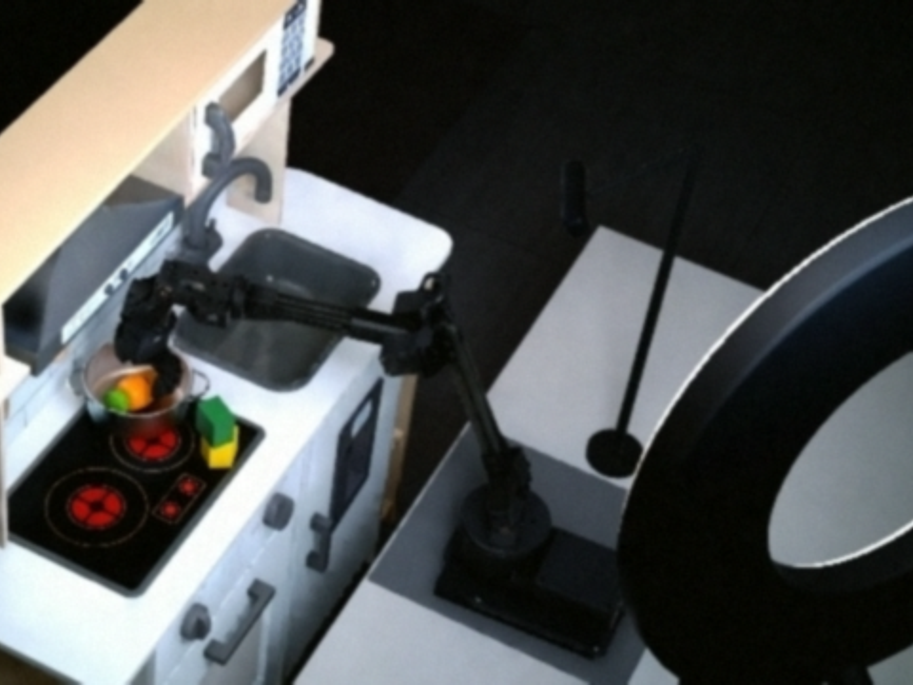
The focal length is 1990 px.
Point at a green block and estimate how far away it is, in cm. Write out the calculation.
Location: (217, 425)
Endpoints: (205, 401), (226, 443)
Size in the image = sqrt((226 - 205)^2 + (443 - 401)^2) = 47 px
Real size: about 5.1 cm
Distance = focal length * real size / size in the image = 1990 * 5.1 / 47 = 215.9 cm
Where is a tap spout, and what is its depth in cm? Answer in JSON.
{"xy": [194, 219], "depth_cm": 232.6}
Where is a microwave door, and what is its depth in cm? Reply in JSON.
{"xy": [272, 78], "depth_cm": 217.9}
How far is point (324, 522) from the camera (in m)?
2.41
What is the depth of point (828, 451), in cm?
247.1
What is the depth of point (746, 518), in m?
0.98
